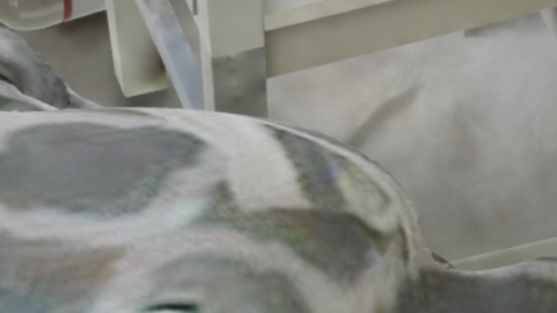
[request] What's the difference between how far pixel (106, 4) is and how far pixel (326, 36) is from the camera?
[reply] 1 foot
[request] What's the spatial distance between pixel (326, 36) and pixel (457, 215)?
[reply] 1 foot
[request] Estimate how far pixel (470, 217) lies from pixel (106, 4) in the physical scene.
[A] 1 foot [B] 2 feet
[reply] [A] 1 foot
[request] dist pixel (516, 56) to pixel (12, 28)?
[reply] 1 foot
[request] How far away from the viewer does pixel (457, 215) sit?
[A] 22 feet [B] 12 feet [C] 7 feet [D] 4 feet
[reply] [C] 7 feet
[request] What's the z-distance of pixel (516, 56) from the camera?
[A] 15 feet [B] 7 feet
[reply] [B] 7 feet
